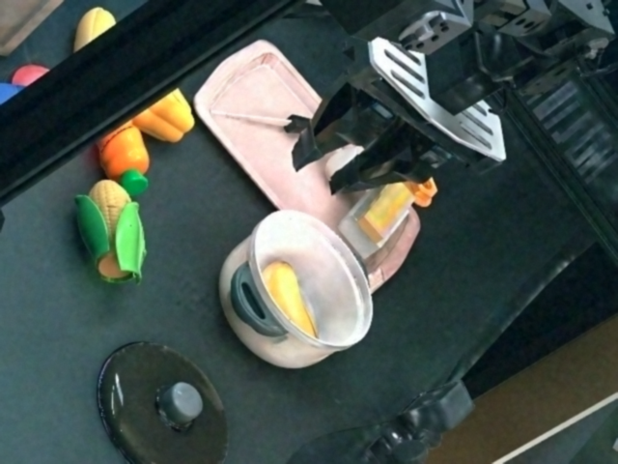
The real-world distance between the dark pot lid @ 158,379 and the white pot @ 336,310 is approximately 0.2 m.
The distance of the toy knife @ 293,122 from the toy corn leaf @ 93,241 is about 0.3 m.
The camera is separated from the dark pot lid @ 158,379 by 1.2 m.
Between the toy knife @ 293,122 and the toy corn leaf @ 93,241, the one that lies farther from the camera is the toy knife.
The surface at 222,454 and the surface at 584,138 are 0.7 m apart.
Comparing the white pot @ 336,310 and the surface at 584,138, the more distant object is the surface at 584,138.
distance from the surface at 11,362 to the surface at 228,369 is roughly 0.2 m
